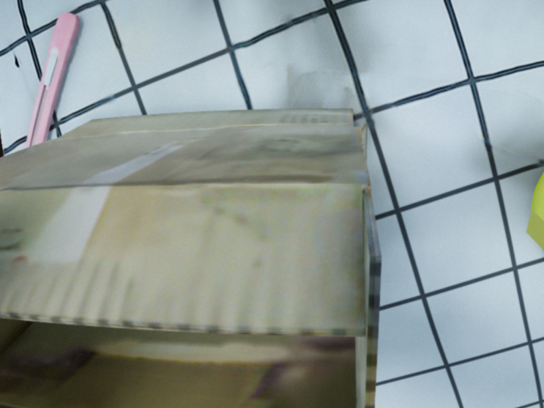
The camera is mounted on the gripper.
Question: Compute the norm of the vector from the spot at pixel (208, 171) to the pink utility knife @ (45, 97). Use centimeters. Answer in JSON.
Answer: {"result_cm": 24.4}

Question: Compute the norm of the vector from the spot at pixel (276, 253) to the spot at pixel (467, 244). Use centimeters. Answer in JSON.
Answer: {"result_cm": 25.4}

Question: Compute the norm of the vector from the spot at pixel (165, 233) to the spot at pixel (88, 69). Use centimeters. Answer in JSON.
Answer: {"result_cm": 25.8}

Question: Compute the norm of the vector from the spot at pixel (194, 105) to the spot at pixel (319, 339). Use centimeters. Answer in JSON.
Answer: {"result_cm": 18.8}

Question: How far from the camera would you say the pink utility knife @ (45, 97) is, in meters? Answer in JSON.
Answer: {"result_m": 0.343}

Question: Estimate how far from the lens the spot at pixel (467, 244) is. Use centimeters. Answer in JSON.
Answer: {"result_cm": 33.7}

